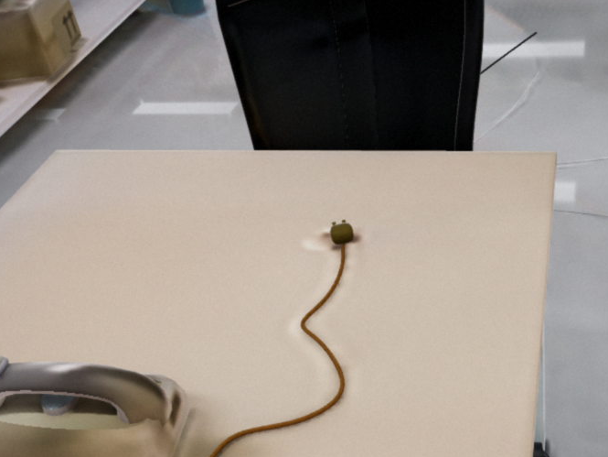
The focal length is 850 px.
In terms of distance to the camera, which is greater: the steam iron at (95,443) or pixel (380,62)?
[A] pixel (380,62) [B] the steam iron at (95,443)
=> [A] pixel (380,62)
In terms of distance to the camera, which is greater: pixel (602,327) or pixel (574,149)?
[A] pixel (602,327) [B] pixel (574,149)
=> [B] pixel (574,149)
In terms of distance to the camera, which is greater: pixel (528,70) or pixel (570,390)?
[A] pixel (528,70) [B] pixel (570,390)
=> [A] pixel (528,70)
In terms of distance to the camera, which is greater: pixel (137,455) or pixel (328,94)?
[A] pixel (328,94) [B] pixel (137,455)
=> [A] pixel (328,94)
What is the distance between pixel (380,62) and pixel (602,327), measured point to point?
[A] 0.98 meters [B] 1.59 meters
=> [A] 0.98 meters
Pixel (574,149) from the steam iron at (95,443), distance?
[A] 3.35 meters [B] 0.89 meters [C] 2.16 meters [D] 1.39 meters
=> [C] 2.16 meters
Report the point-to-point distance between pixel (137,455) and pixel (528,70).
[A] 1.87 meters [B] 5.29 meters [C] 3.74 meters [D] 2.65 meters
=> [D] 2.65 meters
